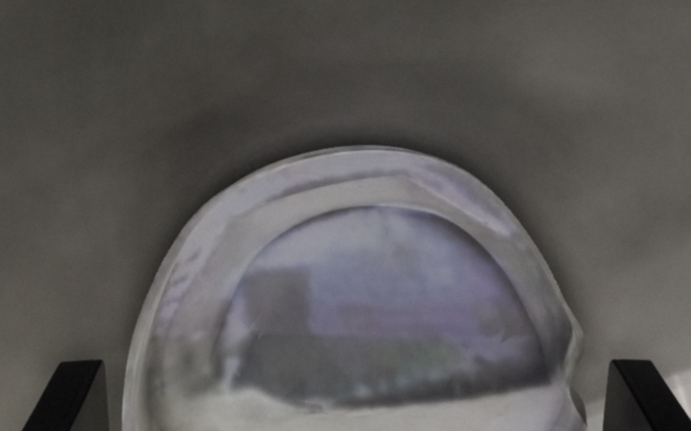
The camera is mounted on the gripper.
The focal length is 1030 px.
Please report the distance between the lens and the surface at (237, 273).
7.1 inches
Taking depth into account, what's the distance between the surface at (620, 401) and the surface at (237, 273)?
2.7 inches
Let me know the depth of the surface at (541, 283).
6.8 inches
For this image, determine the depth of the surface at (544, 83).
7.0 inches
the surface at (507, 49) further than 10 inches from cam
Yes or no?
no
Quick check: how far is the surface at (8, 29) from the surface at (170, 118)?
1.2 inches
